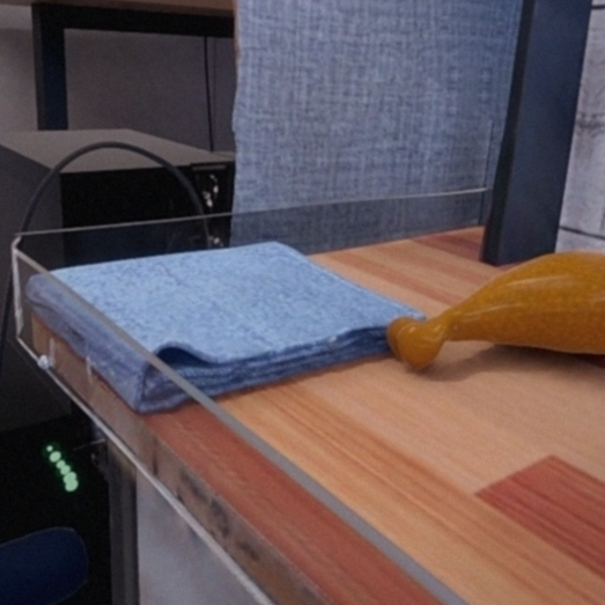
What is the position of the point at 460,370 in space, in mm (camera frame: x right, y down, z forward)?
(49, 21, 222)

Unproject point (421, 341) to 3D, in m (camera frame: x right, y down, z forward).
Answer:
(0.035, 0.011, 0.212)

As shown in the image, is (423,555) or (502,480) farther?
(502,480)

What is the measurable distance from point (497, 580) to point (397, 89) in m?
0.309

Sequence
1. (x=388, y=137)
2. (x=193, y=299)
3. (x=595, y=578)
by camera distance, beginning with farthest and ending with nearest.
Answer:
(x=388, y=137) > (x=193, y=299) > (x=595, y=578)

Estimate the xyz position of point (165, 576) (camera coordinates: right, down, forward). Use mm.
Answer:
(-42, 84, 228)

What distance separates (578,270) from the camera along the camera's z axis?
0.213 metres

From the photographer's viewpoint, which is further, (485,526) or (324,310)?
(324,310)

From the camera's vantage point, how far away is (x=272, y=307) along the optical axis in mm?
238

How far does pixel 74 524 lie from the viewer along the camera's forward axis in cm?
59.5

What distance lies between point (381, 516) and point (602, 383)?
101 mm

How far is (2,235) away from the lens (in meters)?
0.591

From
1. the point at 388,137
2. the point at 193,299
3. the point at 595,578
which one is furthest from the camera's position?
the point at 388,137

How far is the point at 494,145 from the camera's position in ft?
1.502

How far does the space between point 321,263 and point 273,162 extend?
0.208 ft

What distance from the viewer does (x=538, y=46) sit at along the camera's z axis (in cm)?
30.7

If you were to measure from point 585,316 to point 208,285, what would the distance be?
0.126 meters

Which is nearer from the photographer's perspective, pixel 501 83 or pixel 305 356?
pixel 305 356

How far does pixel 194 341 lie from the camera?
0.205 metres

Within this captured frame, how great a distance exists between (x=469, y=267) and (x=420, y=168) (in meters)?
0.112

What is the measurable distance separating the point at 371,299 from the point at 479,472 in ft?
0.298

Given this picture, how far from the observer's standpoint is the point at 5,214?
0.576 meters

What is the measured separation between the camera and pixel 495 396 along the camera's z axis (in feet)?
0.679
